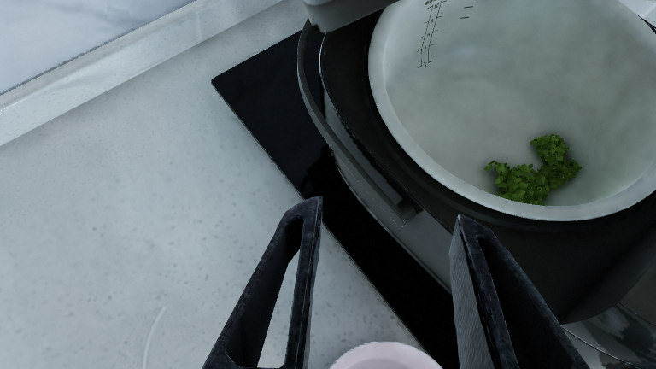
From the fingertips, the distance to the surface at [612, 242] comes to 25.8 centimetres.
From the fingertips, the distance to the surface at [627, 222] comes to 27.1 centimetres.
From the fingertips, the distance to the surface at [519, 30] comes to 40.2 centimetres.
